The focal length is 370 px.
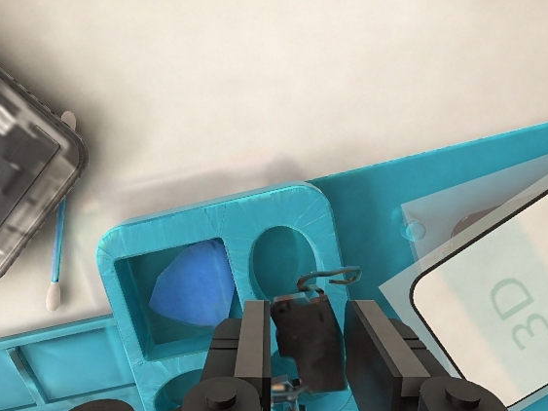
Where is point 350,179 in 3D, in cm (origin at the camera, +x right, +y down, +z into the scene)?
(2.9, -0.9, 14.3)

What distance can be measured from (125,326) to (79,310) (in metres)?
0.028

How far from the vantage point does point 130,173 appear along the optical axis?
144 millimetres

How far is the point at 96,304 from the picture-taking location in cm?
15.0

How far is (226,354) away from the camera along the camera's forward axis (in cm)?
7.8

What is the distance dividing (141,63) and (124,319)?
9.5 cm

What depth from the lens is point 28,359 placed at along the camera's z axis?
0.149 metres

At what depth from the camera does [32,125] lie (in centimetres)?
12.8

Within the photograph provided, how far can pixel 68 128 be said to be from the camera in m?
0.129

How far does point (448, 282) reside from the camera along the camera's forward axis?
139 millimetres

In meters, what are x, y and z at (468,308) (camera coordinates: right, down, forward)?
(0.073, 0.039, 0.140)

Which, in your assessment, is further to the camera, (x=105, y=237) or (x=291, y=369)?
(x=291, y=369)

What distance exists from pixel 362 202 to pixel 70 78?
11.8cm

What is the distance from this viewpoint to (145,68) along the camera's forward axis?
13.9 cm

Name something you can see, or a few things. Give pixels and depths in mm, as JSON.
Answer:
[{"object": "black phone module", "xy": [319, 358], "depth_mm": 101}, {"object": "blue cotton swab", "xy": [51, 305], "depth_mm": 144}, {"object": "clear plastic sheet", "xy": [421, 216], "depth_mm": 138}, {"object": "blue pick", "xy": [190, 280], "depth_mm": 145}]

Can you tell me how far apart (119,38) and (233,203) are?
7.2cm
